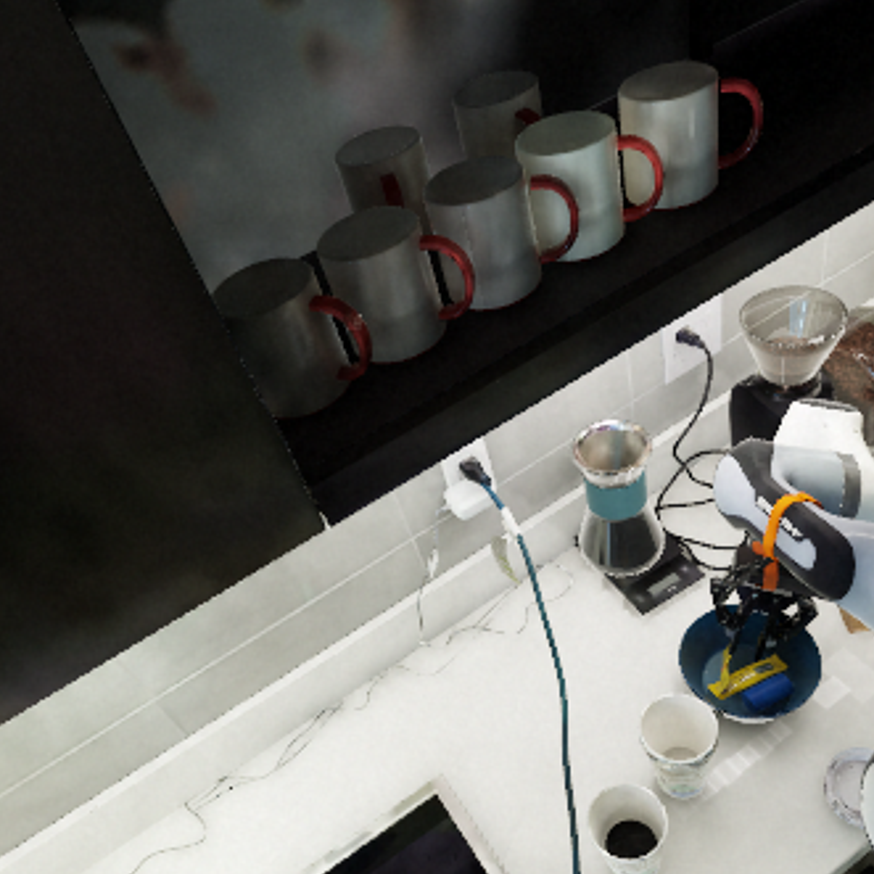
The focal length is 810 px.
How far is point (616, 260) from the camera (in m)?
0.687
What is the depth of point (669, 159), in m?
0.690
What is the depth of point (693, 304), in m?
0.686
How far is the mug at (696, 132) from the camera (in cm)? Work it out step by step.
Physical size ≈ 11.0 cm
Endpoints: (673, 63), (715, 188)
Size in the image = sqrt((715 - 673)^2 + (188 - 63)^2) = 132 px
Distance = focal length * physical size / size in the image = 810 * 11.0 / 132 = 67.5 cm
